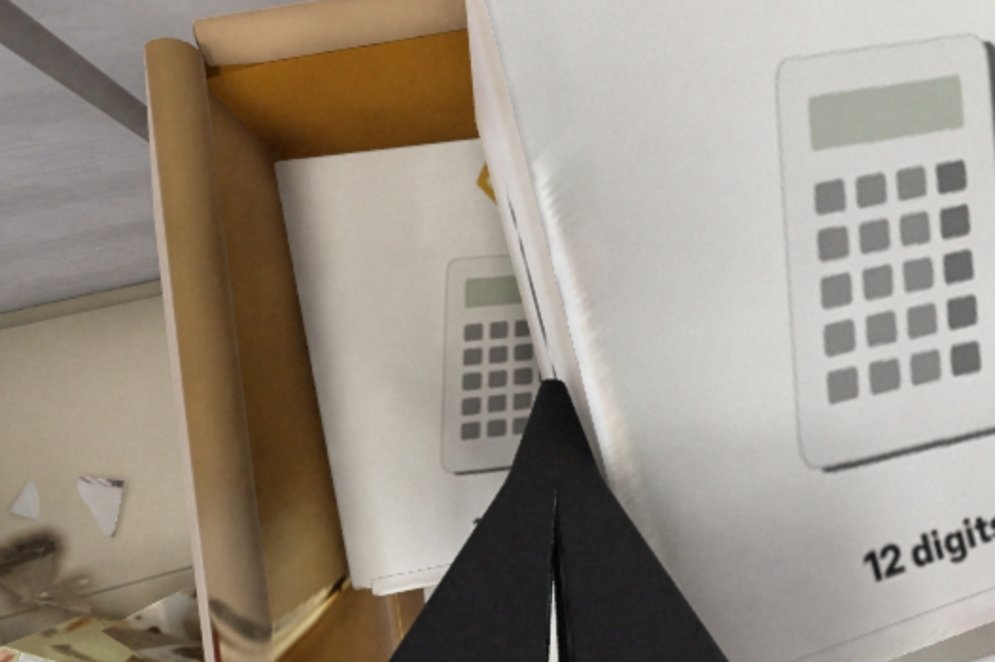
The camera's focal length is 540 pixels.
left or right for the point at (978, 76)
right

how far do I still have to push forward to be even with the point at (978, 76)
approximately 3.3 cm

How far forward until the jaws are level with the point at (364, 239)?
approximately 7.2 cm

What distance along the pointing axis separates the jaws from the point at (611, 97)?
approximately 2.1 cm

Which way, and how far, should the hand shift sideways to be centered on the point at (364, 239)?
left: 6.1 cm

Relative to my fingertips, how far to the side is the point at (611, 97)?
right: 1.0 cm

